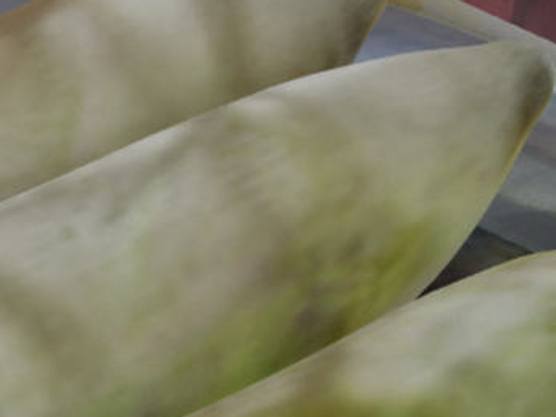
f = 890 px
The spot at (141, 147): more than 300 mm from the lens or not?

no

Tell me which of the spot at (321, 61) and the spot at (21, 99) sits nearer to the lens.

the spot at (21, 99)

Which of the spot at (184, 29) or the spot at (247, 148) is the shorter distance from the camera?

the spot at (247, 148)

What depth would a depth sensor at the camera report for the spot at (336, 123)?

~129 mm

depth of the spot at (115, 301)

~106 mm

